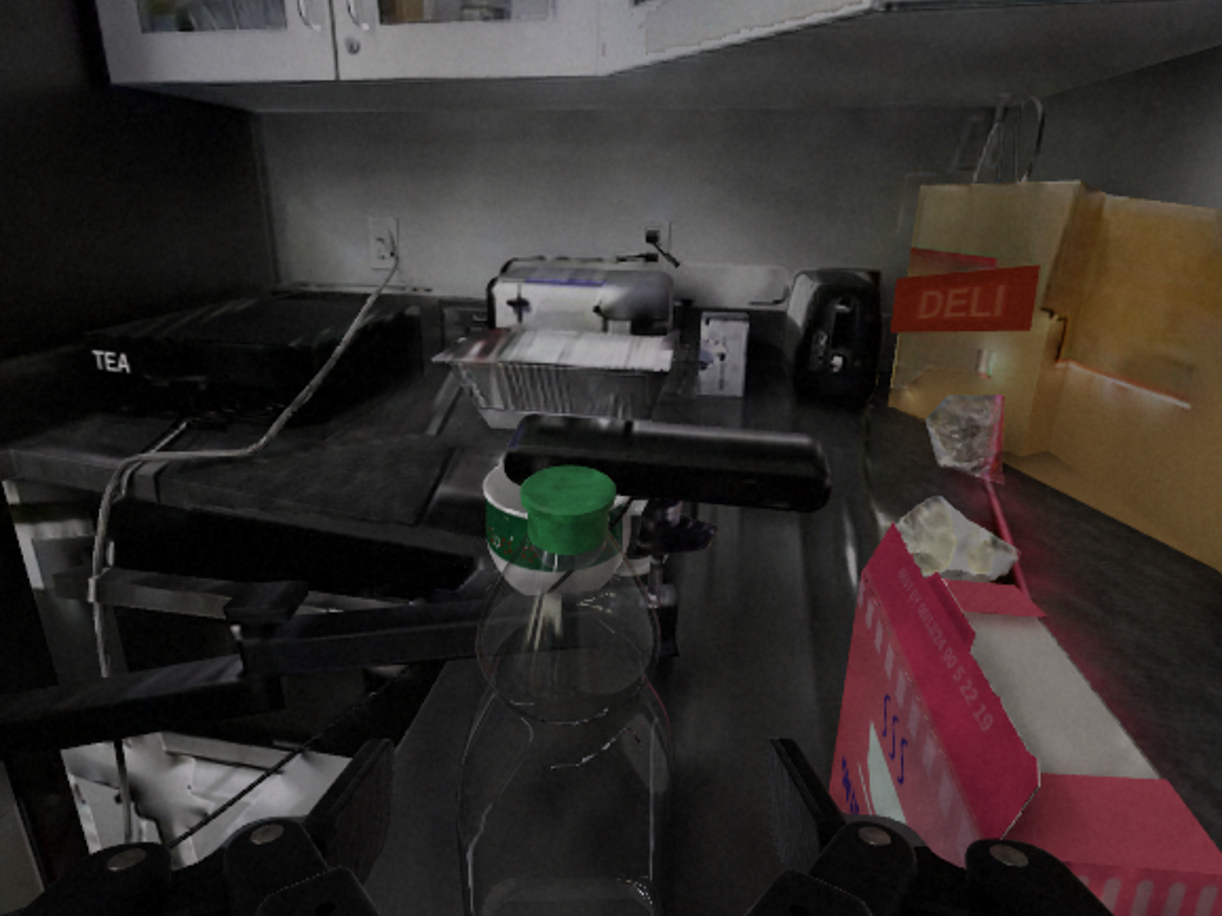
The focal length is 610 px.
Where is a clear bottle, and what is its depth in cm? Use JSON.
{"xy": [532, 760], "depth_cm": 19.8}
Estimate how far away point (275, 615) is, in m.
0.315
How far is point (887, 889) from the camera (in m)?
0.088
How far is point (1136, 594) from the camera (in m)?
0.513
